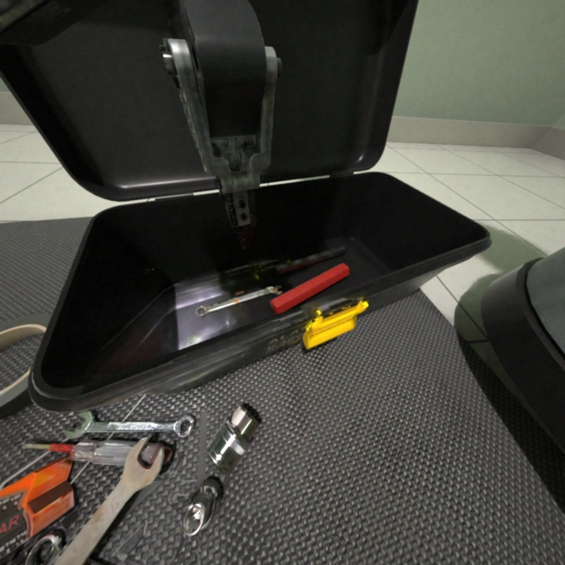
measured depth of the clear handled screwdriver at column 112, row 452 - 144 mm
measured depth of the small chrome socket at column 212, row 496 - 131 mm
measured depth of the open end wrench at column 79, row 540 - 115 mm
measured depth of the large chrome socket at column 236, row 434 - 144 mm
